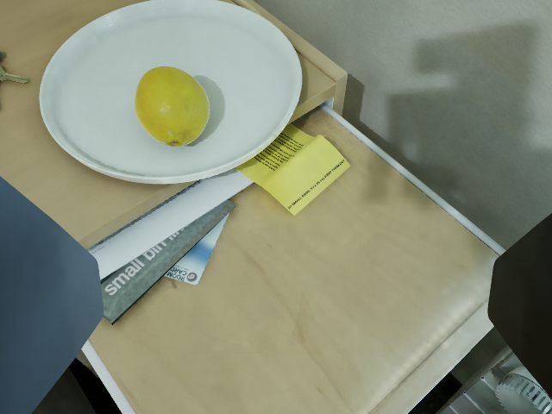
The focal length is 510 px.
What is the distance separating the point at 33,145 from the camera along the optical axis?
1.634 ft

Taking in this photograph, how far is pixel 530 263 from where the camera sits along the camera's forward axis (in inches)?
3.06

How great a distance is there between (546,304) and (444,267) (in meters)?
0.405

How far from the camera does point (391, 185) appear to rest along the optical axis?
512 mm

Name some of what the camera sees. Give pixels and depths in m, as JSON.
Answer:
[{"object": "dark grey packet", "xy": [133, 282], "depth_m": 0.449}, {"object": "yellow lemon", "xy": [173, 101], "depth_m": 0.440}, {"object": "plastic card", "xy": [186, 269], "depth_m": 0.459}]

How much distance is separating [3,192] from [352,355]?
386mm

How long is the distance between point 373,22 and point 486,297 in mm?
363

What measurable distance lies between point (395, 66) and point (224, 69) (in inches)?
8.86

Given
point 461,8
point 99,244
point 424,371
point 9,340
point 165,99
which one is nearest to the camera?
point 9,340

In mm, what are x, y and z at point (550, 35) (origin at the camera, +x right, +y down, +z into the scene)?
(249, -155, 451)

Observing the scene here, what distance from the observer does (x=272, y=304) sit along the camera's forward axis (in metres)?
0.442

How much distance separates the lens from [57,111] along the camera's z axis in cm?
51.1

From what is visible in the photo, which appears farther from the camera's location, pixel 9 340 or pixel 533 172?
pixel 533 172

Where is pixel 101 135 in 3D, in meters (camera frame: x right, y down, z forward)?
(-0.169, -0.069, 0.495)

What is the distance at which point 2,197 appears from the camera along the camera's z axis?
6.4cm

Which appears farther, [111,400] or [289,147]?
[111,400]

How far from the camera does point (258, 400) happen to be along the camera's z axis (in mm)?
397

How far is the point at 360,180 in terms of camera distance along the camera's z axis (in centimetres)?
51.6
